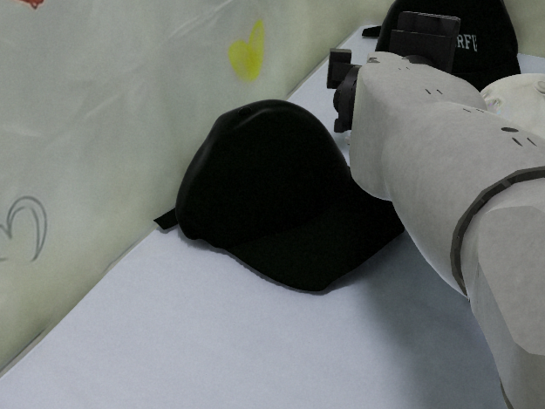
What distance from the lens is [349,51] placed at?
858 mm

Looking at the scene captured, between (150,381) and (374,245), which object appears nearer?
(150,381)

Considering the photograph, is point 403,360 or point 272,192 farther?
point 272,192

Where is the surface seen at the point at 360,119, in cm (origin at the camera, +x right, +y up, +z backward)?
(7.3, 7.0, -62.3)

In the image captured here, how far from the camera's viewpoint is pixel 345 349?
2.280 feet

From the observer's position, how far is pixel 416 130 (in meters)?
0.52

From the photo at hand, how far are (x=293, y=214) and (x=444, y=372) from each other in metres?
0.22

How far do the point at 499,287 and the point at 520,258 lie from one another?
1.6 centimetres

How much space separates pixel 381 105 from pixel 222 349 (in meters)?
0.28

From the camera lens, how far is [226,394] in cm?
66.9

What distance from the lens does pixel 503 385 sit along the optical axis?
34.5 cm

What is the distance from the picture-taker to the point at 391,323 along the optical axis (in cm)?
71.3

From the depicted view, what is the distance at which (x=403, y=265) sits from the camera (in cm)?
77.0

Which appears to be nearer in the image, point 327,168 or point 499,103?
point 499,103

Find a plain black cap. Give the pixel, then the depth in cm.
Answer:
(292, 188), 76.9 cm

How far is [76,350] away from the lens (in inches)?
28.59

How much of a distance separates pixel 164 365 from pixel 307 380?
0.14m

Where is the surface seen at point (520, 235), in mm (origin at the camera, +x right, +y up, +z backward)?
(116, -15, -357)
